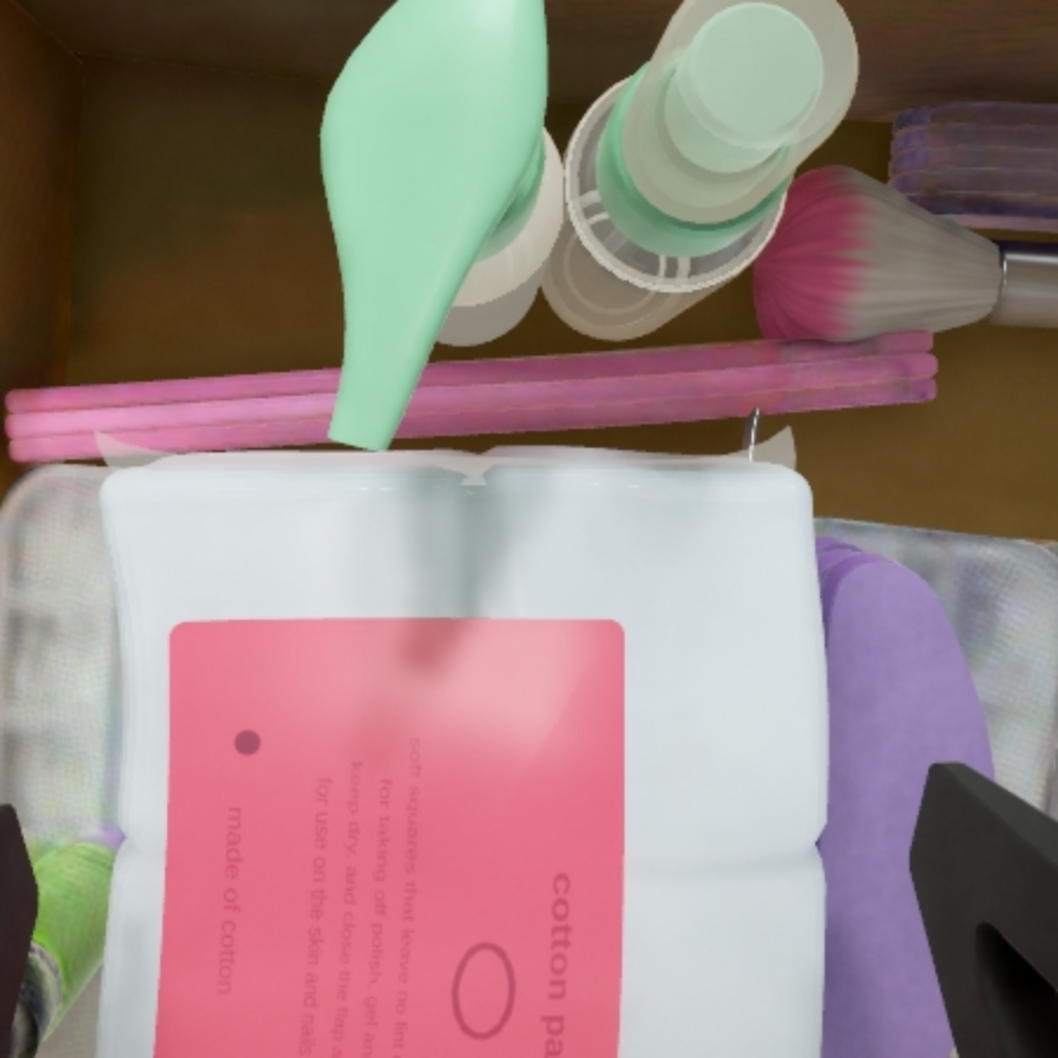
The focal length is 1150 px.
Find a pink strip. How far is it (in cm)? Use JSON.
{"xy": [453, 389], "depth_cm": 19.1}
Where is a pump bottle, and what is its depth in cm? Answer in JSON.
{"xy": [444, 60], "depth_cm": 9.8}
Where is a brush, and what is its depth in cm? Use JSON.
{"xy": [851, 258], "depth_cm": 18.7}
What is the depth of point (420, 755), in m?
0.149
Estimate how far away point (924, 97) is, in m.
0.199
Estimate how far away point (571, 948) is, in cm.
14.9
